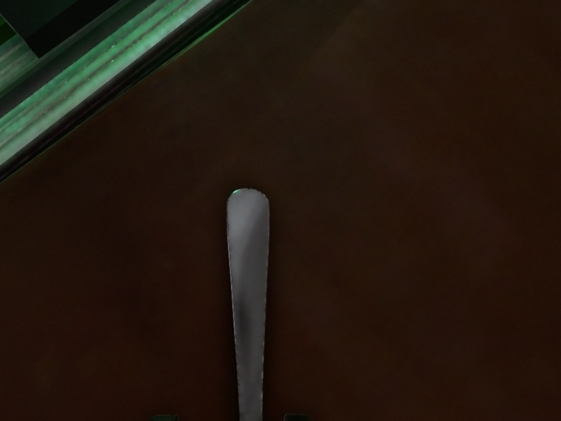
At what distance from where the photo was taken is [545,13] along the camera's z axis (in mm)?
174

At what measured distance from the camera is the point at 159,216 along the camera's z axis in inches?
5.94

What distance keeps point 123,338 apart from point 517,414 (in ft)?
0.373

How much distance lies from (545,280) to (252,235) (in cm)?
8.8

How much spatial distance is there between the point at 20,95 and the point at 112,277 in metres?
0.082

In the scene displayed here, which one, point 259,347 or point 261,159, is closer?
point 259,347

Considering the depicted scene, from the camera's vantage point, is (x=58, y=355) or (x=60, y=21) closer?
(x=58, y=355)

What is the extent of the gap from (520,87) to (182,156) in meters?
0.112

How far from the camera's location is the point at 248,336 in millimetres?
137

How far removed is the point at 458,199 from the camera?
157 millimetres

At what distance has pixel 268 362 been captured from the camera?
0.142 metres

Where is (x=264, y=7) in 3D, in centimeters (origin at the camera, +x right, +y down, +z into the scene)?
(-0.6, -7.0, 17.0)

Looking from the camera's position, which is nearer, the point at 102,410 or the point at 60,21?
the point at 102,410

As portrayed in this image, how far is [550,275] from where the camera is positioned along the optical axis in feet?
0.500

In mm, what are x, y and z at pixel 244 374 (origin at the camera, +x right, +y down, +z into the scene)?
(-10, 44, 133)

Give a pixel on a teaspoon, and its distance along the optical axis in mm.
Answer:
[242, 220], 148 mm

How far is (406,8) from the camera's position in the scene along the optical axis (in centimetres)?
17.2

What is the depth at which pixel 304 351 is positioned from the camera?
0.143 m
